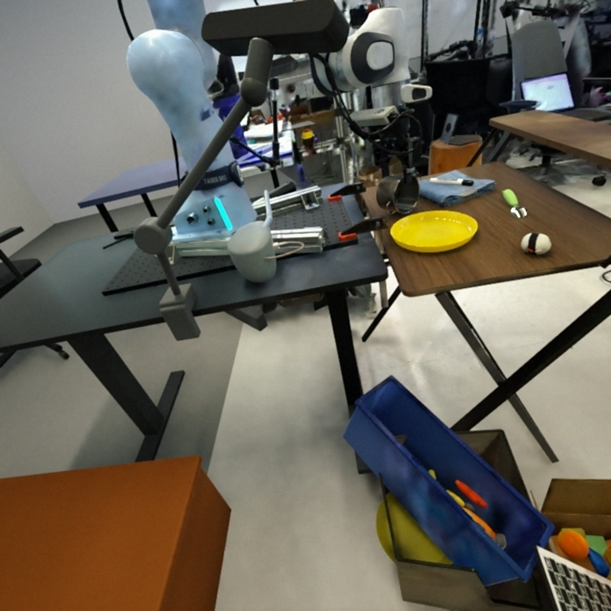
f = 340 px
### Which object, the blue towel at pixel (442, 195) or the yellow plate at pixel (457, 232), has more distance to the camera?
The blue towel.

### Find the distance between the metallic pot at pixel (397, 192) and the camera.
Approx. 946 millimeters.

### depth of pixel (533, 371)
Approx. 715 millimeters.

